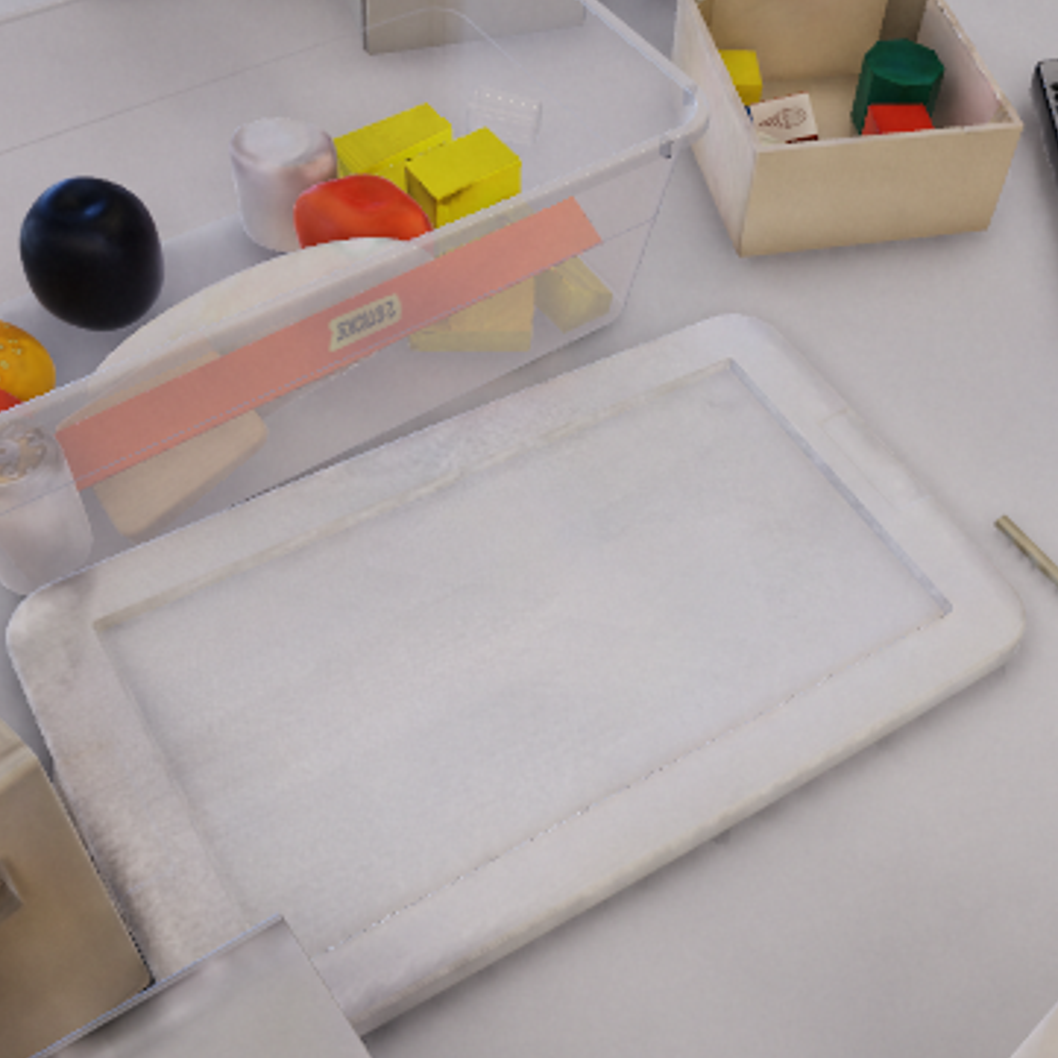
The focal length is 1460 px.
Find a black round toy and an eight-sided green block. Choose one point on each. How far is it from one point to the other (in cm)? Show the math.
Black round toy: at (101, 285), depth ≈ 58.9 cm
Eight-sided green block: at (918, 71), depth ≈ 72.7 cm
Offset across the image ≈ 37.7 cm
Depth offset = 72.7 - 58.9 = 13.8 cm
Total distance = √(offset across the image² + depth offset²) = √(37.7² + 13.8²) = 40.1 cm
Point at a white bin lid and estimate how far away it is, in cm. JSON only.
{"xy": [605, 531], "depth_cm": 57.5}
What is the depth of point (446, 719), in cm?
51.7
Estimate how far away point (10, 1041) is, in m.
0.41
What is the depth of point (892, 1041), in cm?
47.2
